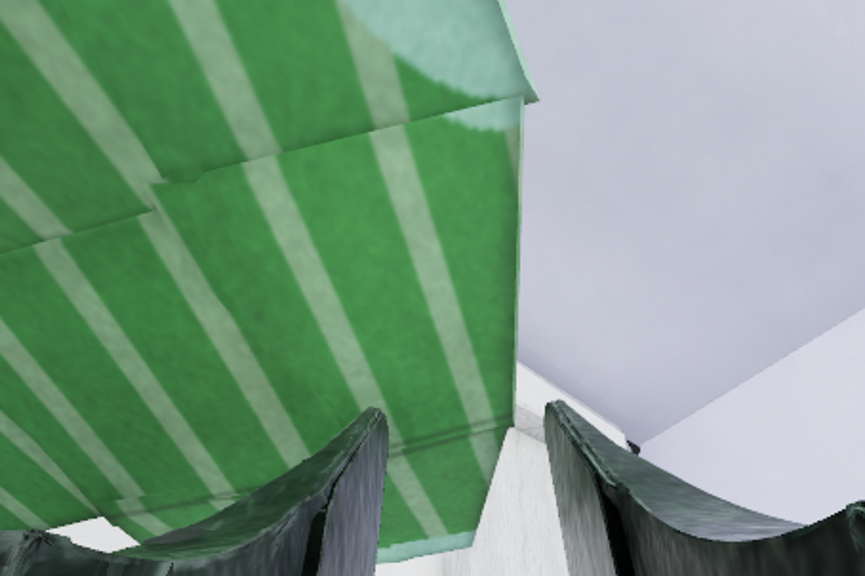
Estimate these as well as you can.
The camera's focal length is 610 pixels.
**Question:** How far are the tips of the gripper jaws from the surface at <294, 2>? (in centimeters) Roughly is fine.
**Answer:** around 8 centimeters

